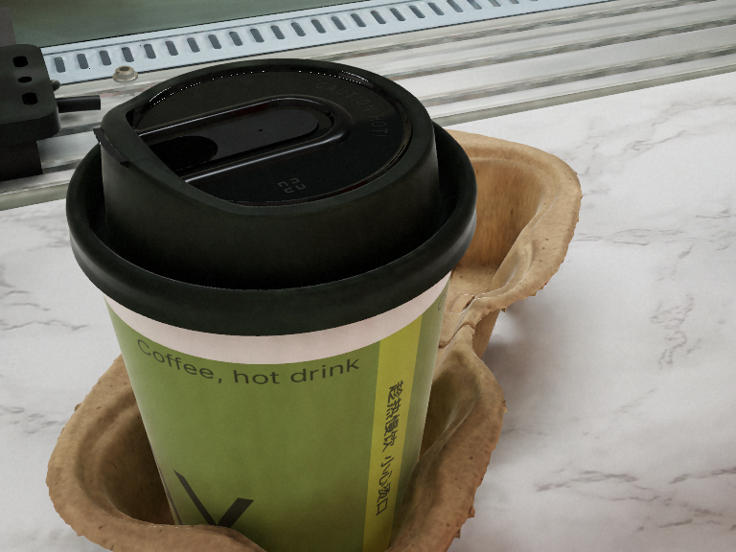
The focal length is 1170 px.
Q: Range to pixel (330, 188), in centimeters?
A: 23.4 cm or so.
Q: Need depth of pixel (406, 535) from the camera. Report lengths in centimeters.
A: About 27.3 cm.
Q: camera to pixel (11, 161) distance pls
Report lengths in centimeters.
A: Roughly 48.4 cm from the viewpoint.
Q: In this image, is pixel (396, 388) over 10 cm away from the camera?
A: yes
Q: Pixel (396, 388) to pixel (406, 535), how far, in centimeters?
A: roughly 3.8 cm
